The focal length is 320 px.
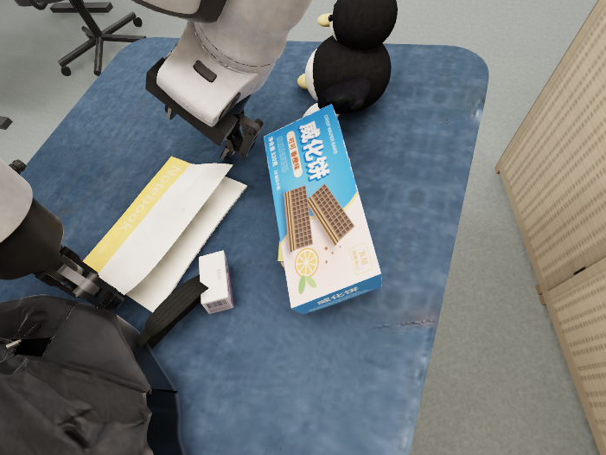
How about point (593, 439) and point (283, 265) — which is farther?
point (593, 439)

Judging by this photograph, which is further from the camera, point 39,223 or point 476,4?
point 476,4

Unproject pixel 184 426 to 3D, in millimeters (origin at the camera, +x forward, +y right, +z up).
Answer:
(317, -127, -212)

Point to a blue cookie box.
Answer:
(303, 153)

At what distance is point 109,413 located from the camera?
10.43 inches

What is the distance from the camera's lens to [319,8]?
2.052m

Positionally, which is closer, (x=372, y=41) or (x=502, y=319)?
(x=372, y=41)

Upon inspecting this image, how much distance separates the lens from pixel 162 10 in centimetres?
24.3

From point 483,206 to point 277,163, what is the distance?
1111 mm

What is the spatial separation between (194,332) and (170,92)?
0.850ft

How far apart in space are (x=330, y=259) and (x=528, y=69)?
173.6cm

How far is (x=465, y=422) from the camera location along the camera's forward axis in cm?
90.4

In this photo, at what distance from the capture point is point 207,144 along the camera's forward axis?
1.722 ft

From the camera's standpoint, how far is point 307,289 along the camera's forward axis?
0.953 feet

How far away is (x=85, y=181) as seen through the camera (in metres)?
0.521

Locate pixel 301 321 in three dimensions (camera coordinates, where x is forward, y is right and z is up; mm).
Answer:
(361, -4, -109)

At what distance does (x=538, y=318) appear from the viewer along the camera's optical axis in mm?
1027

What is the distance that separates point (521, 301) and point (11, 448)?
1.238 metres
